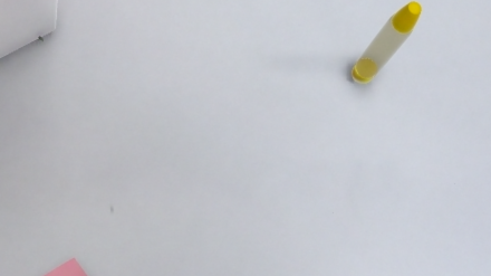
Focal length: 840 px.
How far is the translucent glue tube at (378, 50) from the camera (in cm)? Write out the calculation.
Physical span ≈ 2.3 cm
Edges: (370, 43), (389, 59)
Span in the image = sqrt((389 - 370)^2 + (59 - 43)^2) = 25 px
Distance = focal length * physical span / span in the image = 840 * 2.3 / 25 = 77.3 cm
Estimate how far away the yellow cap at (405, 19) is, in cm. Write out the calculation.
Physical span ≈ 3.0 cm
Edges: (396, 29), (420, 5)
Span in the image = sqrt((420 - 396)^2 + (29 - 5)^2) = 34 px
Distance = focal length * physical span / span in the image = 840 * 3.0 / 34 = 74.1 cm
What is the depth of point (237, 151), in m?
0.80
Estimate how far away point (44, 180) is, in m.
0.75
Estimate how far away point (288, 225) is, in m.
0.78
